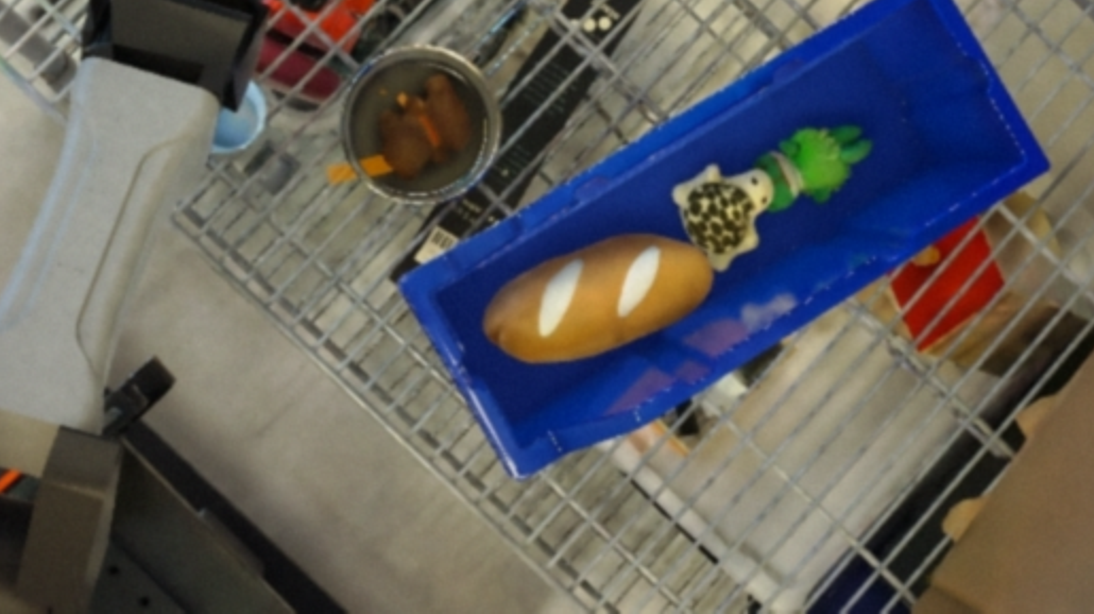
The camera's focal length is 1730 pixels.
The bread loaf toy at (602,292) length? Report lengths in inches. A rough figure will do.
6 inches.
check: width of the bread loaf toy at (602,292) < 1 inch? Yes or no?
No.
